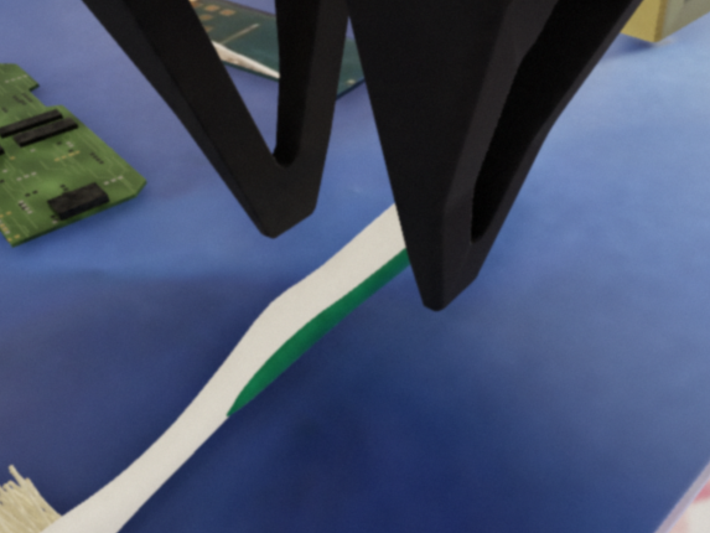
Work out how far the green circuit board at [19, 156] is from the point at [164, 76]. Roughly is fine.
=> ~9cm.
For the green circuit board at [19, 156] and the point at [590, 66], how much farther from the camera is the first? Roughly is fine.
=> ~8cm.
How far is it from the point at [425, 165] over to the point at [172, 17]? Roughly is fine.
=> ~5cm.
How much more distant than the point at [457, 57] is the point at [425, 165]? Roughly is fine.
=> ~2cm.
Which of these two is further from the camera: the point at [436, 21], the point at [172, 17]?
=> The point at [172, 17].
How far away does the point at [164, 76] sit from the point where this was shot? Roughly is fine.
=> ~12cm.
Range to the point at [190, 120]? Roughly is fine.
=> ~13cm.
